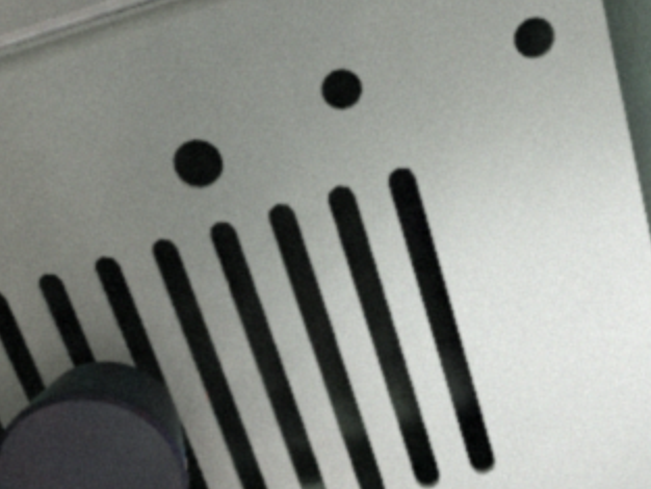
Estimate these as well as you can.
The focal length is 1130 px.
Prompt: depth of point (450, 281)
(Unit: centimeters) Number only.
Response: 11.2

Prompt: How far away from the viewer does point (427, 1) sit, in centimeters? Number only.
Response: 10.3

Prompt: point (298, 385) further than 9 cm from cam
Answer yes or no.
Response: Yes.

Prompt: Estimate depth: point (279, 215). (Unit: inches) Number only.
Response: 4.7

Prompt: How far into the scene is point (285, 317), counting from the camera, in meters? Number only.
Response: 0.113

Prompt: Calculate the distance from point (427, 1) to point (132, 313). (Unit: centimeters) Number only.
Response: 4.6

